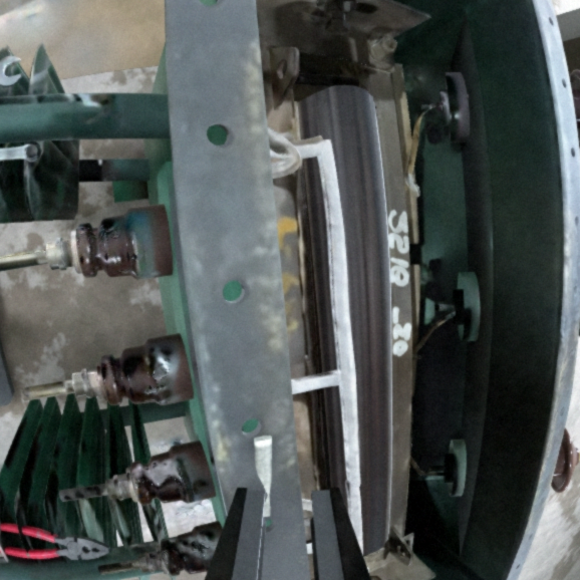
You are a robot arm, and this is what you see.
(1) Now find how far the surface at [323, 100] is from the red handled pliers at [74, 542].
A) 286 mm B) 570 mm
Solution: B
(2) what depth is the red handled pliers at [74, 542] at
A) 573 mm B) 1256 mm C) 848 mm D) 387 mm
Solution: D
(3) I'd like to know the distance between the surface at [220, 575] and the surface at [509, 227].
A) 395 mm B) 254 mm
Solution: A
(4) which one is more distant the surface at [135, 197] or the surface at [323, 100]
A) the surface at [135, 197] B) the surface at [323, 100]
Solution: A
(5) What's the depth of the surface at [200, 207] in this frame?
A) 99 mm B) 61 mm C) 159 mm
Solution: C
